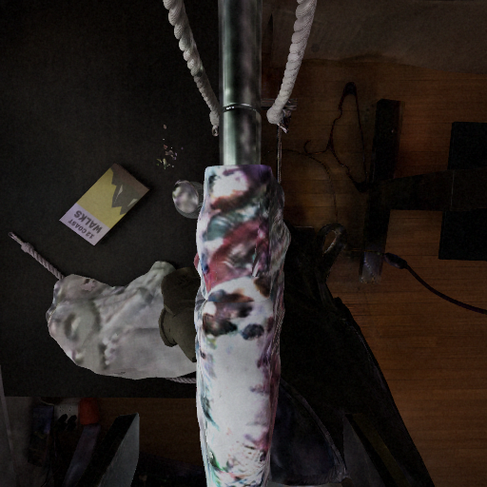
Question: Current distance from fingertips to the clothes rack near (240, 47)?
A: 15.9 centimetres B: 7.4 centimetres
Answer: A

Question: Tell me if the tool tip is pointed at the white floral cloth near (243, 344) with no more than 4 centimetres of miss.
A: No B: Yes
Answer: B

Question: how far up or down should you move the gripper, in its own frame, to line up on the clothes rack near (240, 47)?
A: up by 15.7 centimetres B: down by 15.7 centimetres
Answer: A

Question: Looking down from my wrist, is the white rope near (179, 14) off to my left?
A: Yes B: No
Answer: A

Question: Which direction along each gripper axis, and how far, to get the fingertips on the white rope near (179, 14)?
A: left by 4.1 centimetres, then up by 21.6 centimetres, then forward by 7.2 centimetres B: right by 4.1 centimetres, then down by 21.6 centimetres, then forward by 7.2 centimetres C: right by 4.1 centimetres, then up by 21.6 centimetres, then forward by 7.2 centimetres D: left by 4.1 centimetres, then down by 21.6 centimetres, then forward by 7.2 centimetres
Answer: A

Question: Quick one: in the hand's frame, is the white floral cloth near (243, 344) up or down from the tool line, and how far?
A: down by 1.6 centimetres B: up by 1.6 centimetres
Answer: B

